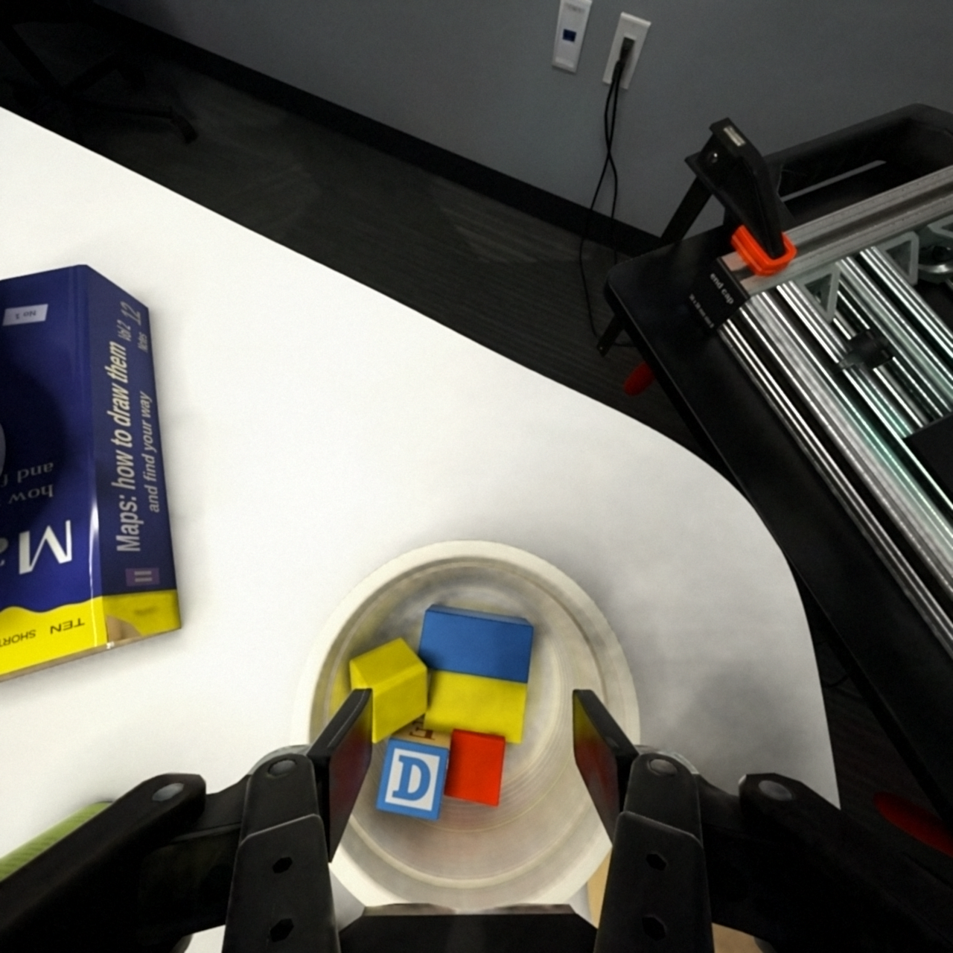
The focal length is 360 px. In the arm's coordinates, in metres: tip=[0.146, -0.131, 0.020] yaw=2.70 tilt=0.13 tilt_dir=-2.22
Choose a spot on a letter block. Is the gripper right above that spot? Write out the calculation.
Letter block: pixel (401, 773)
Spot straight below the gripper: (470, 661)
Error right in the picture ≈ -0.032 m
Error up in the picture ≈ -0.045 m
Picture right, in the arm's axes = (cos(yaw), sin(yaw)) = (cos(2.70), sin(2.70)) = (-0.904, 0.427)
Picture up, in the arm's axes = (-sin(yaw), cos(yaw)) = (-0.427, -0.904)
Move = error right × picture right + error up × picture up = -0.032 × (-0.904, 0.427) + (-0.045) × (-0.427, -0.904) = (0.048, 0.027) m
New position = tip + move = (0.146, -0.131) + (0.048, 0.027) = (0.194, -0.104) m
Length of the move = √(0.048² + 0.027²) = 0.055 m
Lined up (within 0.02 m)? 0.055 ≥ 0.02, so no
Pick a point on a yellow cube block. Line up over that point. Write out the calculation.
Yellow cube block: pixel (391, 688)
Spot straight below the gripper: (470, 661)
Error right in the picture ≈ -0.036 m
Error up in the picture ≈ -0.006 m
Picture right, in the arm's axes = (cos(yaw), sin(yaw)) = (cos(2.70), sin(2.70)) = (-0.904, 0.427)
Picture up, in the arm's axes = (-sin(yaw), cos(yaw)) = (-0.427, -0.904)
Move = error right × picture right + error up × picture up = -0.036 × (-0.904, 0.427) + (-0.006) × (-0.427, -0.904) = (0.035, -0.010) m
New position = tip + move = (0.146, -0.131) + (0.035, -0.010) = (0.181, -0.141) m
Length of the move = √(0.035² + (-0.010)²) = 0.036 m
Lined up before moving (within 0.02 m)? 0.036 ≥ 0.02, so no
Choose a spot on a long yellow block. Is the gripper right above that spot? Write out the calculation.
Long yellow block: pixel (496, 695)
Spot straight below the gripper: (470, 661)
Error right in the picture ≈ 0.013 m
Error up in the picture ≈ -0.017 m
Picture right, in the arm's axes = (cos(yaw), sin(yaw)) = (cos(2.70), sin(2.70)) = (-0.904, 0.427)
Picture up, in the arm's axes = (-sin(yaw), cos(yaw)) = (-0.427, -0.904)
Move = error right × picture right + error up × picture up = 0.013 × (-0.904, 0.427) + (-0.017) × (-0.427, -0.904) = (-0.004, 0.021) m
New position = tip + move = (0.146, -0.131) + (-0.004, 0.021) = (0.142, -0.110) m
Length of the move = √((-0.004)² + 0.021²) = 0.021 m
Lined up (within 0.02 m)? 0.021 ≥ 0.02, so no
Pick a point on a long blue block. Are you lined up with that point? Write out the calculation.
Long blue block: pixel (508, 655)
Spot straight below the gripper: (470, 661)
Error right in the picture ≈ 0.020 m
Error up in the picture ≈ 0.003 m
Picture right, in the arm's axes = (cos(yaw), sin(yaw)) = (cos(2.70), sin(2.70)) = (-0.904, 0.427)
Picture up, in the arm's axes = (-sin(yaw), cos(yaw)) = (-0.427, -0.904)
Move = error right × picture right + error up × picture up = 0.020 × (-0.904, 0.427) + 0.003 × (-0.427, -0.904) = (-0.019, 0.006) m
New position = tip + move = (0.146, -0.131) + (-0.019, 0.006) = (0.127, -0.125) m
Length of the move = √((-0.019)² + 0.006²) = 0.01992 m
Lined up (within 0.02 m)? 0.01992 < 0.02, so yes
